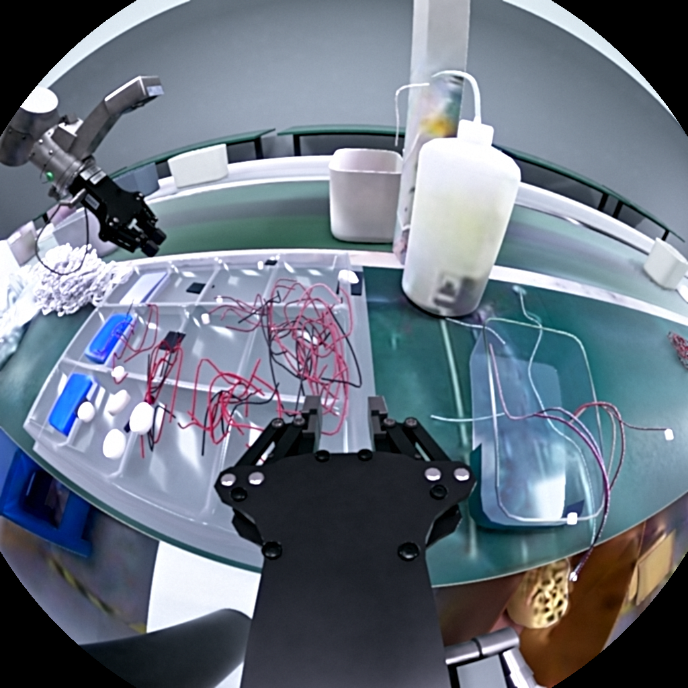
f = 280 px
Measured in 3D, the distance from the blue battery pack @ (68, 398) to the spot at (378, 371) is 0.336 metres.
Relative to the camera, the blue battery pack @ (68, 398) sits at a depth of 0.189 metres.
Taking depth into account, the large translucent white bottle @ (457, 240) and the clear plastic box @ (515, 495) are 0.219 metres apart.
